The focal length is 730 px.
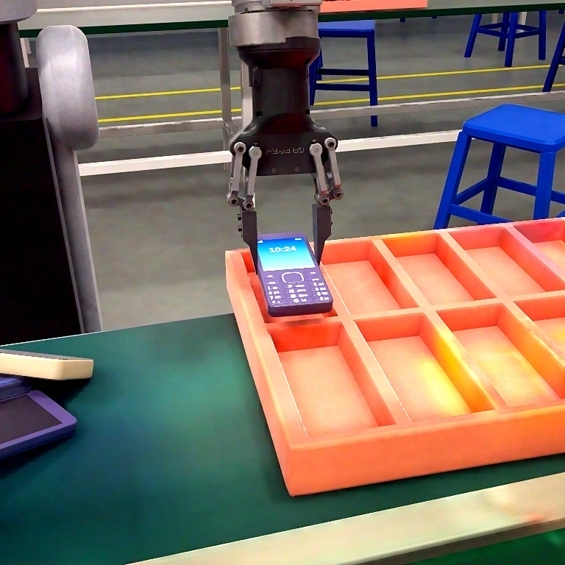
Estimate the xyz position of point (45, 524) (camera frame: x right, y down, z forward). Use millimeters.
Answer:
(-159, 163, 495)

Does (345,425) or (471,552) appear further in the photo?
(345,425)

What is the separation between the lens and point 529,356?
2.024ft

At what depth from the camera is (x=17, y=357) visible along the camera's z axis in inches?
22.62

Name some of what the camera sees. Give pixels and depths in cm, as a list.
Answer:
- purple-blue phone [283,263]: 66.1 cm

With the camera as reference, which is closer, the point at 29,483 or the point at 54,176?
the point at 29,483

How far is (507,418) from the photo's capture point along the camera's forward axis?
0.52 m

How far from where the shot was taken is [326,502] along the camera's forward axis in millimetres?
510

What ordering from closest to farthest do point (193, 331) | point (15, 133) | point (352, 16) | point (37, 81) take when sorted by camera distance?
1. point (193, 331)
2. point (15, 133)
3. point (37, 81)
4. point (352, 16)

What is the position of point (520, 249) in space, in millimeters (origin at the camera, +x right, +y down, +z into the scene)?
(248, -34, 766)

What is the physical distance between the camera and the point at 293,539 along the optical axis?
47.6 cm

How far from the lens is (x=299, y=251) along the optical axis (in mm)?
680

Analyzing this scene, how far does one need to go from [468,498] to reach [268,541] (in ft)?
0.47

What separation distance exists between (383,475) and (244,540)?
111mm

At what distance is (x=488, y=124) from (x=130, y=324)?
120.4cm

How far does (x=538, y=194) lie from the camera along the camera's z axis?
2.11 metres

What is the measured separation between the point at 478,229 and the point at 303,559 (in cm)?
45.4

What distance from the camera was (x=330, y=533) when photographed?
1.574ft
